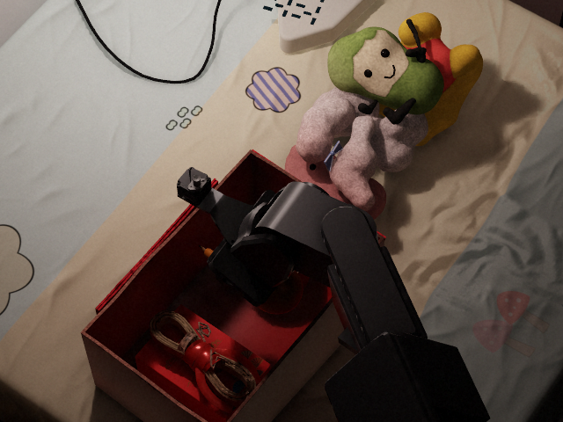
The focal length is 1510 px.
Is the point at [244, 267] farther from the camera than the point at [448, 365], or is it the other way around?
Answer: the point at [244, 267]
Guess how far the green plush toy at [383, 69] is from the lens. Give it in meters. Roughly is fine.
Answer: 1.7 metres
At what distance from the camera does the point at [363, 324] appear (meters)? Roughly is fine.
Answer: 1.3 metres
